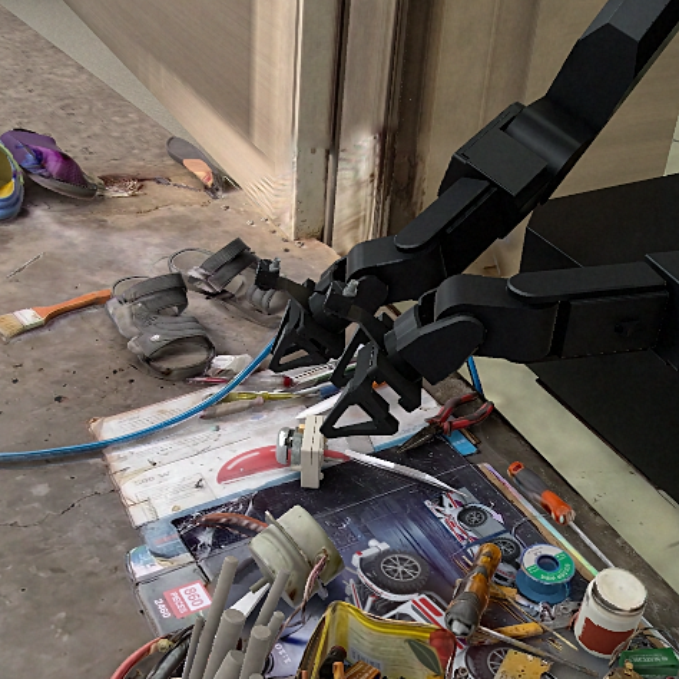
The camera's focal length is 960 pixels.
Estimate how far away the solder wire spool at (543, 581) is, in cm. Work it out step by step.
Real size ≈ 6.0 cm
Opposite edges: (539, 603), (551, 544)
Apparent size = √((551 - 539)² + (603 - 544)²) = 60 px
Distance = focal length · real size / apparent size = 960 · 6.0 / 60 = 96.0 cm
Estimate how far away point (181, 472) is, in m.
1.091
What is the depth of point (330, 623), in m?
0.835
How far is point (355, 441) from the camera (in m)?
1.131
